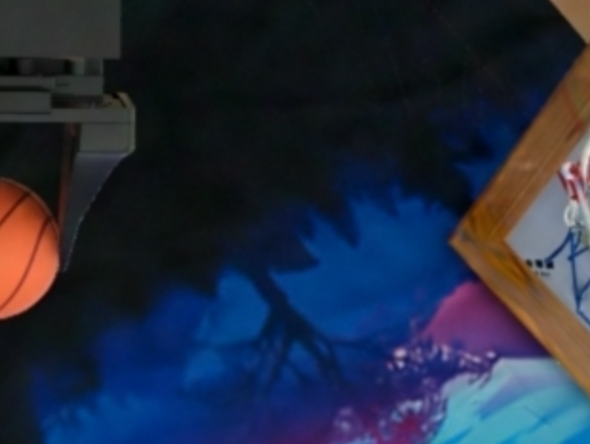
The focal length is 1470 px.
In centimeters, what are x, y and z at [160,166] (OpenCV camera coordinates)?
(-9.1, -3.7, 100.1)

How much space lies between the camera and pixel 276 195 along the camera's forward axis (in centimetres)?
100.3

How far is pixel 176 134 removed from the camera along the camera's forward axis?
1.01 metres

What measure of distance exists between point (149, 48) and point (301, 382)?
0.27 m

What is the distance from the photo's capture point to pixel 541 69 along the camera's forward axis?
110.1cm

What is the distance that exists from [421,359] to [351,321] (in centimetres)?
5.2

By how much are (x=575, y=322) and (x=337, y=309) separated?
15.5 cm

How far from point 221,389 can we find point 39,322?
0.401ft

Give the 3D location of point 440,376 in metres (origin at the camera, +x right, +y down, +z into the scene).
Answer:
(0.094, 0.100, 0.947)

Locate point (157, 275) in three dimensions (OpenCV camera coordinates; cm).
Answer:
(-9.0, 3.5, 95.5)

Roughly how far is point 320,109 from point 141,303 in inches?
8.12

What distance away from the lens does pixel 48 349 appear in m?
0.91

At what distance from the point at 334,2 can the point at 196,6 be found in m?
0.11

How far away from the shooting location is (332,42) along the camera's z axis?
3.554 ft

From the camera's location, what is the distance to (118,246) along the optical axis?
962 mm

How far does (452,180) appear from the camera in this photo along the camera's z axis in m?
1.03

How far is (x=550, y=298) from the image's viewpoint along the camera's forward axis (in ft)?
3.13

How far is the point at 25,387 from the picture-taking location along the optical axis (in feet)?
2.94
